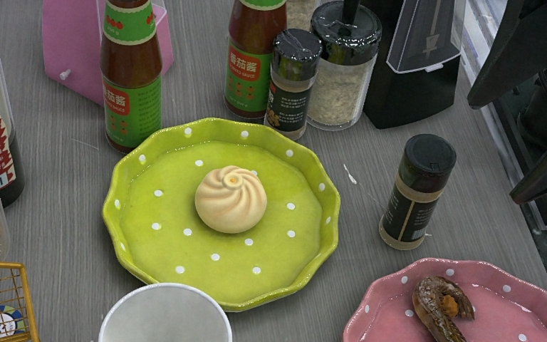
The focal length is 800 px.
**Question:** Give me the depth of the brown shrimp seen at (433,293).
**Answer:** 626mm from the camera.

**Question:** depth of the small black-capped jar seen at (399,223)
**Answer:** I'd estimate 659mm.

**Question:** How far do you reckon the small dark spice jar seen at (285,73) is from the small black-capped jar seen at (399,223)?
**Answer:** 159mm or so.

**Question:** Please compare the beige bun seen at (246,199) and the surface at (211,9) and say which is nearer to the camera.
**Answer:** Going with the beige bun seen at (246,199).

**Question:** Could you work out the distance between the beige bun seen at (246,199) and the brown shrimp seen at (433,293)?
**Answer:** That's roughly 167mm.

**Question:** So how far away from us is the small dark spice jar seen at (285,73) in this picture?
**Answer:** Maybe 685mm.

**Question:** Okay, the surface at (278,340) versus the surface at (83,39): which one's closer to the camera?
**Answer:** It's the surface at (278,340).

